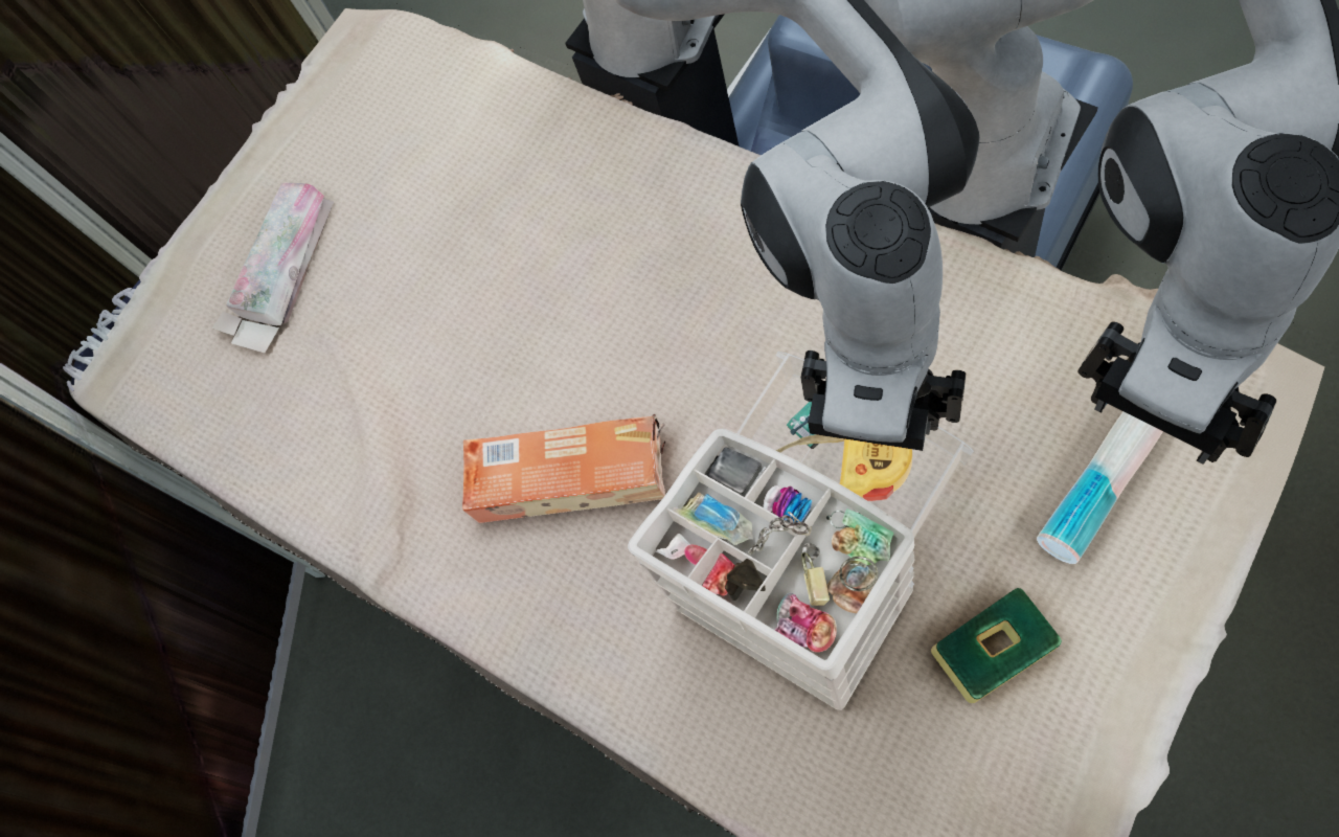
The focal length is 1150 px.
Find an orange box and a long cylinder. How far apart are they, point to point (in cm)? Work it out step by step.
Orange box: at (605, 457), depth ≈ 128.0 cm
Long cylinder: at (1081, 500), depth ≈ 117.4 cm
Offset across the image ≈ 49.4 cm
Depth offset = 128.0 - 117.4 = 10.6 cm
Straight-line distance = √(offset across the image² + depth offset²) = √(49.4² + 10.6²) = 50.5 cm
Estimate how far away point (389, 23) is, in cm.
165.7
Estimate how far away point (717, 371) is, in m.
1.353
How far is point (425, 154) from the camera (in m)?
1.556
